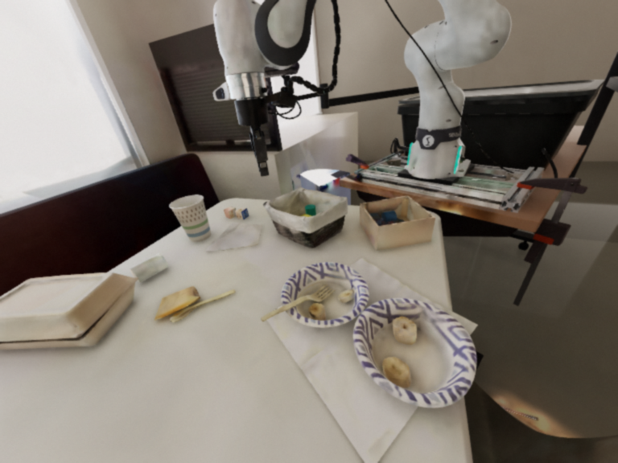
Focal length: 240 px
- I need the actual distance from the point at column 269, row 440 to the wooden box @ column 407, row 230, not the on-screen one. (in cm)
- Straight-line distance, the point at column 269, row 440 to the wooden box @ column 407, row 230: 44.3 centimeters.
- Judging from the image, how far is the point at column 157, row 284 from the patterned paper bowl @ column 442, row 358 (cm)?
- The direct distance between the point at column 157, row 284 and the patterned paper bowl @ column 442, row 358 works out to 56.2 centimeters.
- Range to the wooden box @ column 407, row 230 (cm)?
- The wooden box @ column 407, row 230 sits 53.1 centimeters from the camera.
- Find the real distance, not the image one, between the point at column 278, row 364 and the white patterned paper cup @ column 186, row 215. (in cm)
- Straight-line distance, the point at column 278, row 364 to the white patterned paper cup @ column 186, row 215: 45.7 centimeters.
- Between the point at column 393, row 265 and the takeout box @ column 55, row 303, how far is it (cm)?
- The distance of the takeout box @ column 55, row 303 from the point at column 393, row 265 is about 61.4 centimeters.
